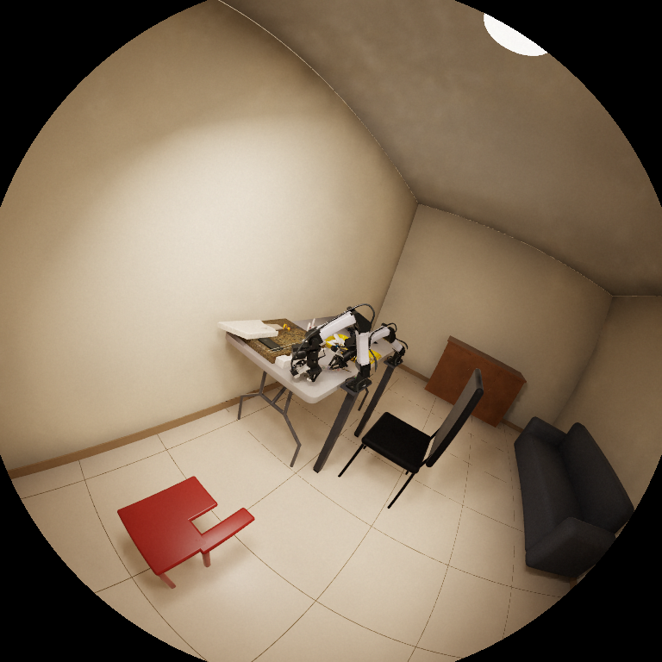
(1) how far away is the white foam block at (244, 327) from the surface at (177, 228)
I need it in centimetres.
Solution: 67.7 centimeters.
(2) Which is more close to camera, the surface at (129, 179) or the surface at (177, 228)?
Solution: The surface at (129, 179).
(3) Could you estimate how far the white foam block at (244, 327) is from the camera (centimetres)?
Solution: 136.9 centimeters.
(4) Guess how far the surface at (87, 266) is from the lens. I need it in centimetres.
Solution: 65.8 centimeters.
(5) how much further is the surface at (316, 154) than the surface at (241, 92) from the cam
I need it in centimetres.
Solution: 66.1 centimeters.
(6) The surface at (371, 360) closer than 80 centimeters to the lens?
Solution: No.
(7) Find the depth of the surface at (202, 338). I need it in centimetres.
Solution: 141.8 centimeters.
(8) Length of the straight line joining the surface at (129, 179) and the surface at (202, 338) (centimetres)?
Solution: 104.3 centimeters.
